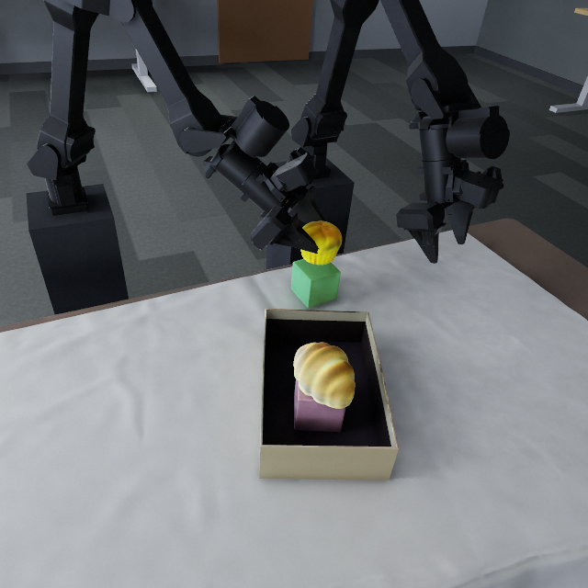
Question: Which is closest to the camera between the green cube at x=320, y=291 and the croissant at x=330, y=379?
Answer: That would be the croissant.

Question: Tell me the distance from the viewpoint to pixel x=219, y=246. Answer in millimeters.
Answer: Somewhere near 2325 millimetres.

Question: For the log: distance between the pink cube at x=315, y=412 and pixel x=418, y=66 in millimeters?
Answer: ~502 millimetres

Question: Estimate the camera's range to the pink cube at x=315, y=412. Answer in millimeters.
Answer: The pink cube at x=315, y=412 sits about 624 millimetres away.

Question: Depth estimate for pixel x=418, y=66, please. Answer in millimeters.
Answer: Pixel x=418, y=66 sits about 708 millimetres away.

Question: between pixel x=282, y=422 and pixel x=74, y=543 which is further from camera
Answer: Pixel x=282, y=422 is further.

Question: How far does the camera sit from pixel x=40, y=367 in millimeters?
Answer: Its depth is about 705 millimetres.

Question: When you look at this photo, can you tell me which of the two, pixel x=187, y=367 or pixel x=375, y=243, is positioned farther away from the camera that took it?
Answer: That would be pixel x=375, y=243.

